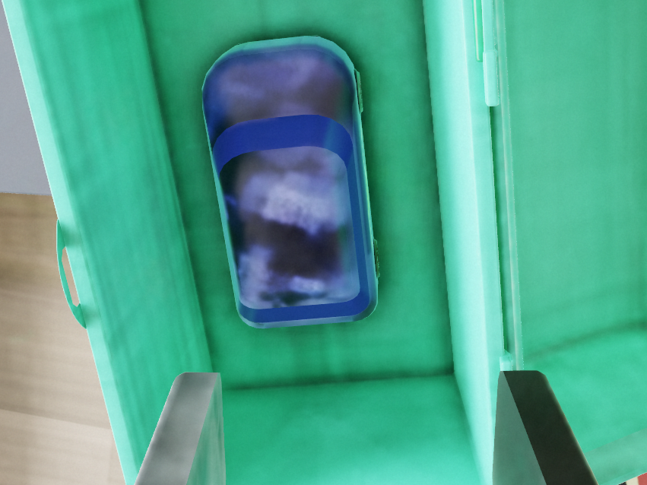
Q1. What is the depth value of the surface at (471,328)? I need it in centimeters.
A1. 18.0 cm.

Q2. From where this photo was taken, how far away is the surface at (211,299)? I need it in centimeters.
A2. 22.8 cm.

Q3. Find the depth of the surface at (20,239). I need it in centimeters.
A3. 128.8 cm.

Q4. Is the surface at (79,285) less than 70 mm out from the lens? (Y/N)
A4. N.

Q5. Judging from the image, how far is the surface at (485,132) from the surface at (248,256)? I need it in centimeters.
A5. 6.7 cm.

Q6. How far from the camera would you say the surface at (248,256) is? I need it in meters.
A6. 0.191 m.

